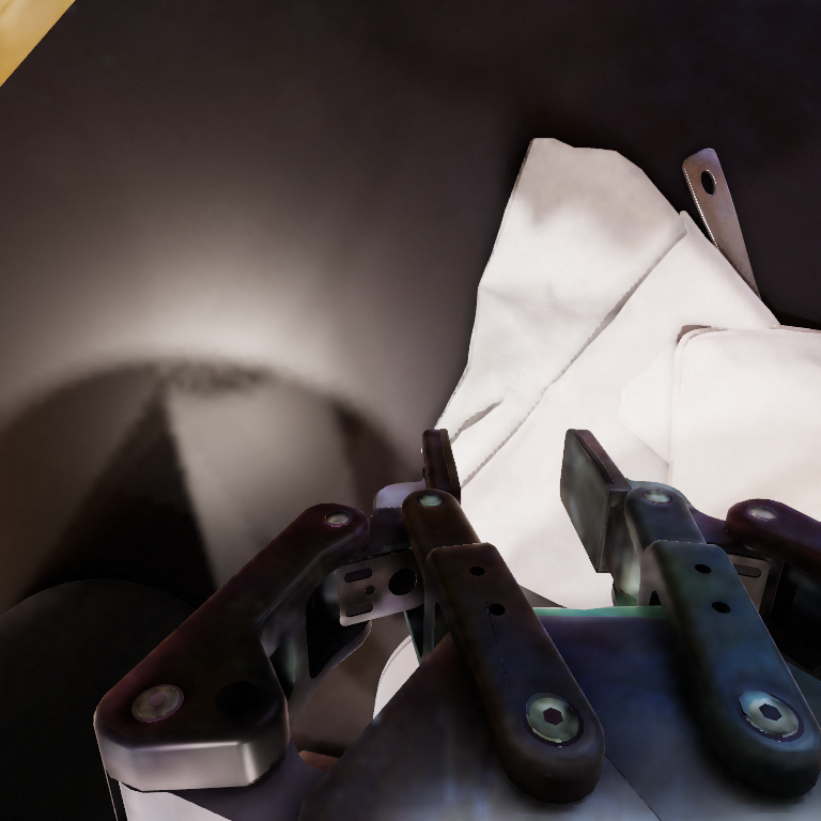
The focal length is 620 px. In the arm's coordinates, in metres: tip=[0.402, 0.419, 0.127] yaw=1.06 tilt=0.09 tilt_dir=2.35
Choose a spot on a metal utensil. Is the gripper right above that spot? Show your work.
Metal utensil: at (725, 216)
Where the gripper would land: (439, 335)
Error right in the image ≈ 0.157 m
Error up in the image ≈ 0.066 m
Image right, in the arm's axes = (cos(yaw), sin(yaw)) = (cos(1.06), sin(1.06)) = (0.489, 0.872)
Image up, in the arm's axes = (-sin(yaw), cos(yaw)) = (-0.872, 0.489)
Move = error right * image right + error up * image up = 0.157 * (0.489, 0.872) + 0.066 * (-0.872, 0.489) = (0.019, 0.169) m
Target = tip + move = (0.402, 0.419) + (0.019, 0.169) = (0.421, 0.588) m
Length of the move = sqrt(0.019^2 + 0.169^2) = 0.170 m
Lined up (within 0.02 m)? 0.170 >= 0.02, so no
